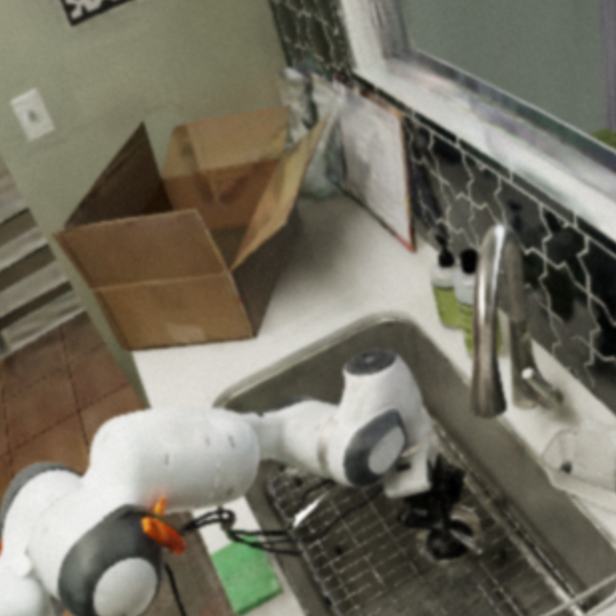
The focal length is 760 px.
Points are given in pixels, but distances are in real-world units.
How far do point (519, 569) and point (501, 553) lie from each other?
42 millimetres

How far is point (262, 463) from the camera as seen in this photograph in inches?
58.62

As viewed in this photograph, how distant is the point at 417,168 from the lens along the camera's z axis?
56.19 inches

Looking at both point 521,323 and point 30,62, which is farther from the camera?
point 30,62

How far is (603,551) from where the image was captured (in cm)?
98.0

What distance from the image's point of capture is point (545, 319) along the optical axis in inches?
46.65

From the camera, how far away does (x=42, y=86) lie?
176.6 centimetres

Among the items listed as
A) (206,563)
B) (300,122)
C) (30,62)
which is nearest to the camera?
(30,62)

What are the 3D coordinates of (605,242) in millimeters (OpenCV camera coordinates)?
(369, -90, 910)

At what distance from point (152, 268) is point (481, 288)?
744mm

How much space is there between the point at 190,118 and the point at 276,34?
305 millimetres

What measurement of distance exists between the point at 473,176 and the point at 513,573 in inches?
26.23

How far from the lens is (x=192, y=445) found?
0.743 m

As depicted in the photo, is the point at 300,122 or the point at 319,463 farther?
the point at 300,122

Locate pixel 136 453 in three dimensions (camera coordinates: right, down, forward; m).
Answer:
(-0.165, 0.133, 0.708)

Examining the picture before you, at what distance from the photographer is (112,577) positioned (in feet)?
2.076

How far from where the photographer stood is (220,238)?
5.936 ft
